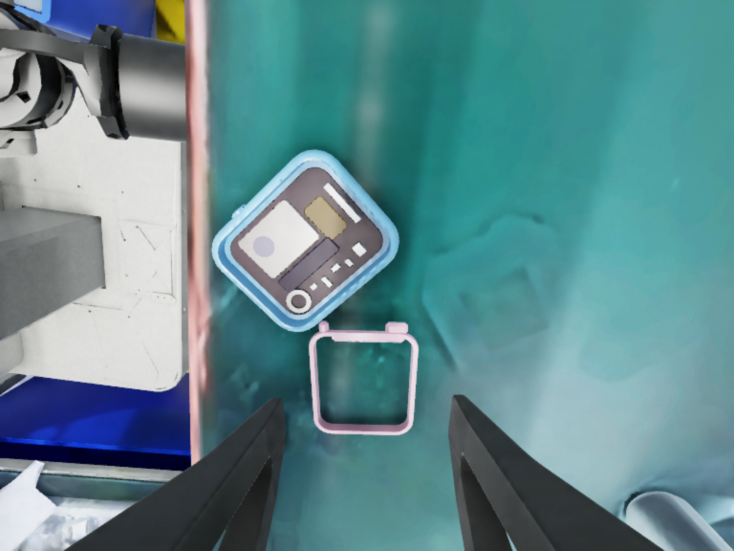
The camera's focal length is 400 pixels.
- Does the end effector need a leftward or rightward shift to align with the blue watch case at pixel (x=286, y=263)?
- Left
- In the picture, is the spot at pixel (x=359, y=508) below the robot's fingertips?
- Yes
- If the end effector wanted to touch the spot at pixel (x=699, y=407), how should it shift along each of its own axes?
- Right: 11.5 cm, down: 2.0 cm and forward: 2.6 cm
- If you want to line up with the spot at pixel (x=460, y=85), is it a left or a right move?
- Right
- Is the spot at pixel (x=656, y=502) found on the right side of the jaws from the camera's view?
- Yes
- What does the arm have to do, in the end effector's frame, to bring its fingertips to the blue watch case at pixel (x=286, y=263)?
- Left: 2.4 cm, up: 3.4 cm and forward: 2.5 cm
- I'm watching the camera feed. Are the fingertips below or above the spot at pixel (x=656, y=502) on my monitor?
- Above
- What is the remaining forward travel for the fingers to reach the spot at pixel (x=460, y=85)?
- 3.7 cm
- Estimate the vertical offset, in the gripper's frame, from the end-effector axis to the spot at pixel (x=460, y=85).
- Up: 8.1 cm
